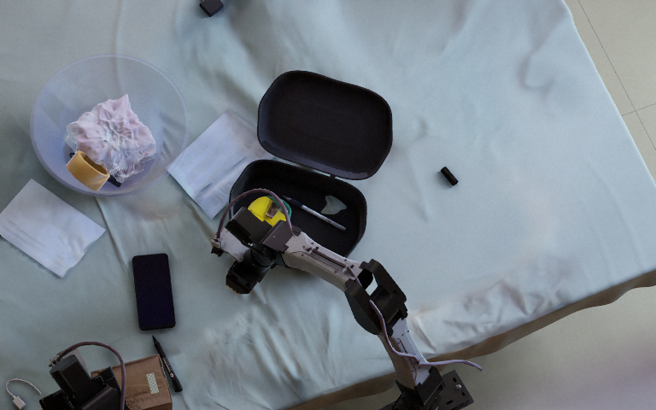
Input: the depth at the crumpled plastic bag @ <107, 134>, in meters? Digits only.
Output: 4.52
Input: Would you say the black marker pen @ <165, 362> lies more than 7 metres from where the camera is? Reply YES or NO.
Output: NO
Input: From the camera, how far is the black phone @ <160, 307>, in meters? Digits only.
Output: 4.45
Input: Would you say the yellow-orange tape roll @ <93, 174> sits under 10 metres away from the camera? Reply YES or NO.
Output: YES
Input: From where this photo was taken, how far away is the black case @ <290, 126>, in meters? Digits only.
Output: 4.56
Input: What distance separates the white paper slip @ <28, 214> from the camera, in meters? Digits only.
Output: 4.52
